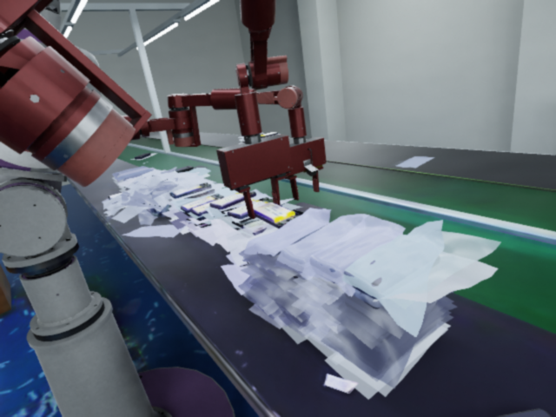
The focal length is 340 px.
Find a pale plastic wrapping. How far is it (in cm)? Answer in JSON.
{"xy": [412, 254], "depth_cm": 49.8}
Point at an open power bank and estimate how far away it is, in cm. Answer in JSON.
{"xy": [267, 214], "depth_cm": 77.2}
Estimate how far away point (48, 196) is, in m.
0.60
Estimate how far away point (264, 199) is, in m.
1.01
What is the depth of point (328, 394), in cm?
47.2
